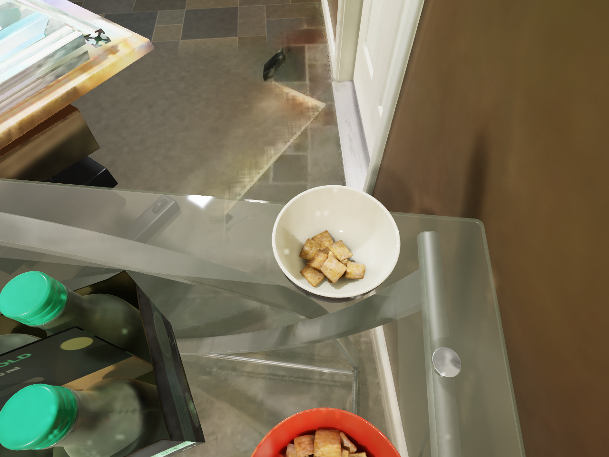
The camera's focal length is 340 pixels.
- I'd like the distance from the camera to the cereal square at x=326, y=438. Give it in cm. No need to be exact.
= 27
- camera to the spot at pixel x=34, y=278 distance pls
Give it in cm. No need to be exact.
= 18
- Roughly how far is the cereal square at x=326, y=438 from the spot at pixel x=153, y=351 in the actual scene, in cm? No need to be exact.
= 15
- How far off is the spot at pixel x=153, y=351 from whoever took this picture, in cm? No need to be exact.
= 23
